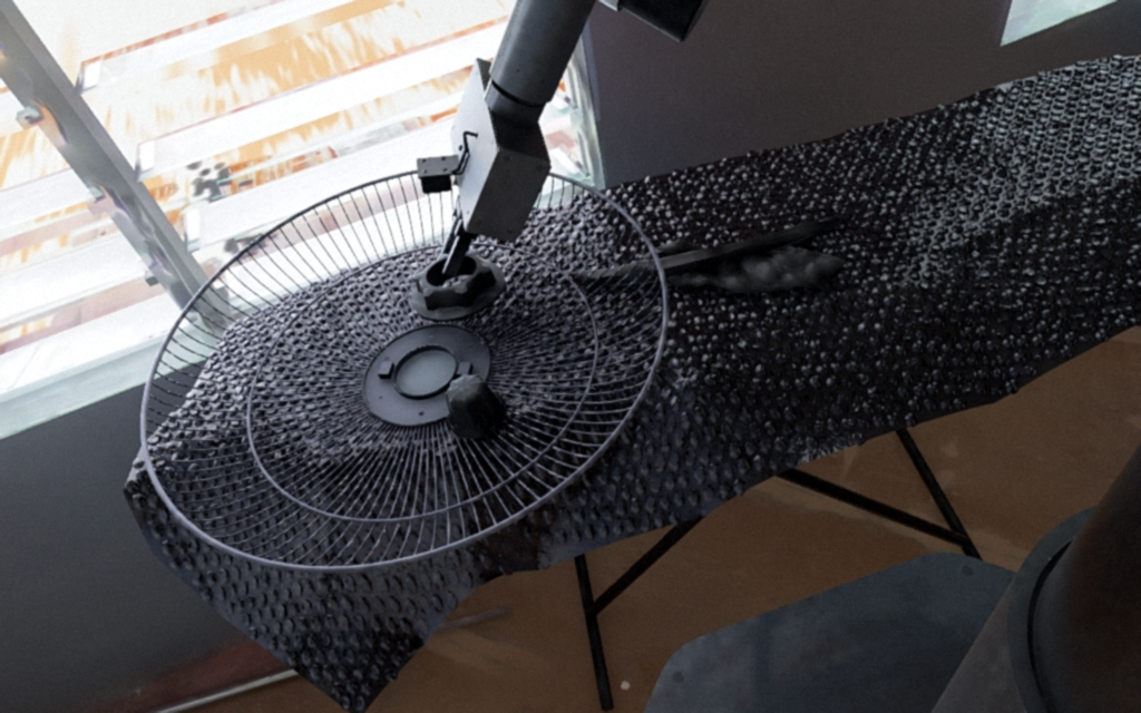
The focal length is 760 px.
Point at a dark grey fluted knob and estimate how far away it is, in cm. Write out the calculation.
Location: (467, 404)
Edges: (449, 386), (493, 430)
Size in pixels = sqrt((493 - 449)^2 + (430 - 386)^2) = 62 px
Physical size: about 4.8 cm
Depth = focal length * physical size / size in pixels = 760 * 4.8 / 62 = 58.8 cm
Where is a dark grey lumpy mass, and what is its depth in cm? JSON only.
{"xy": [757, 267], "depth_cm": 66.7}
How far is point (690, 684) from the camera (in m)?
0.83
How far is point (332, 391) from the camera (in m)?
0.67
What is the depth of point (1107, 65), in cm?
79.9
